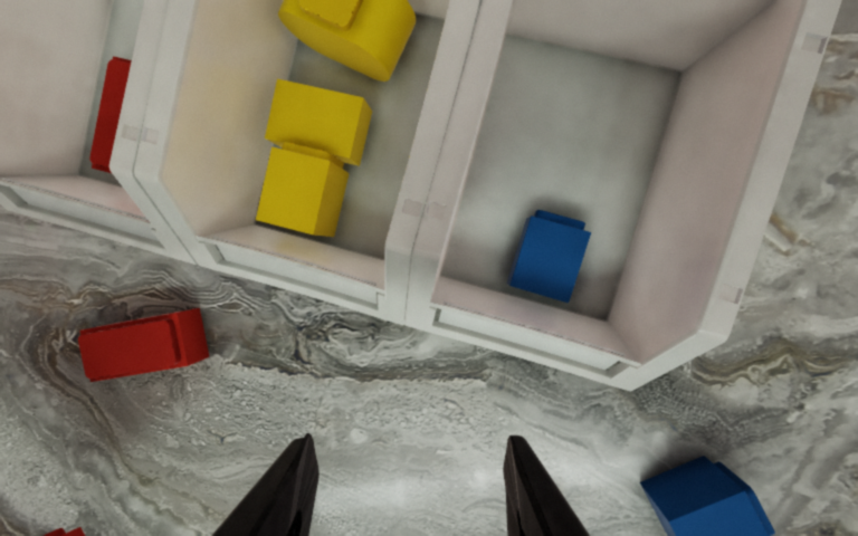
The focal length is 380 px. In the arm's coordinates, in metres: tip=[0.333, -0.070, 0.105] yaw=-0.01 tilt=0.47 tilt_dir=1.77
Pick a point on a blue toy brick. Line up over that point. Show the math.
Blue toy brick: at (550, 237)
Where the gripper would land: (442, 337)
Offset right in the image ≈ 0.057 m
Offset up in the image ≈ 0.059 m
Image right, in the arm's axes = (cos(yaw), sin(yaw)) = (cos(-0.01), sin(-0.01)) = (1.000, -0.010)
Image up, in the arm's axes = (-sin(yaw), cos(yaw)) = (0.010, 1.000)
Move = offset right * image right + offset up * image up = 0.057 * (1.000, -0.010) + 0.059 * (0.010, 1.000) = (0.058, 0.058) m
Target = tip + move = (0.333, -0.070) + (0.058, 0.058) = (0.391, -0.012) m
Length of the move = sqrt(0.058^2 + 0.058^2) = 0.082 m
Lined up before the move (within 0.02 m)? 0.082 >= 0.02, so no
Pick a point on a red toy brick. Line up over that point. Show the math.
Red toy brick: at (180, 338)
Where the gripper would land: (442, 337)
Offset right in the image ≈ -0.152 m
Offset up in the image ≈ -0.001 m
Image right, in the arm's axes = (cos(yaw), sin(yaw)) = (cos(-0.01), sin(-0.01)) = (1.000, -0.010)
Image up, in the arm's axes = (-sin(yaw), cos(yaw)) = (0.010, 1.000)
Move = offset right * image right + offset up * image up = -0.152 * (1.000, -0.010) + (-0.001) * (0.010, 1.000) = (-0.152, 0.001) m
Target = tip + move = (0.333, -0.070) + (-0.152, 0.001) = (0.181, -0.069) m
Length of the move = sqrt((-0.152)^2 + 0.001^2) = 0.152 m
Lined up before the move (within 0.02 m)? 0.152 >= 0.02, so no
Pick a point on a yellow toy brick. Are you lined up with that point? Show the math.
Yellow toy brick: at (316, 107)
Where the gripper would land: (442, 337)
Offset right in the image ≈ -0.065 m
Offset up in the image ≈ 0.126 m
Image right, in the arm's axes = (cos(yaw), sin(yaw)) = (cos(-0.01), sin(-0.01)) = (1.000, -0.010)
Image up, in the arm's axes = (-sin(yaw), cos(yaw)) = (0.010, 1.000)
Move = offset right * image right + offset up * image up = -0.065 * (1.000, -0.010) + 0.126 * (0.010, 1.000) = (-0.064, 0.127) m
Target = tip + move = (0.333, -0.070) + (-0.064, 0.127) = (0.269, 0.057) m
Length of the move = sqrt((-0.064)^2 + 0.127^2) = 0.142 m
Lined up (within 0.02 m)? 0.142 >= 0.02, so no
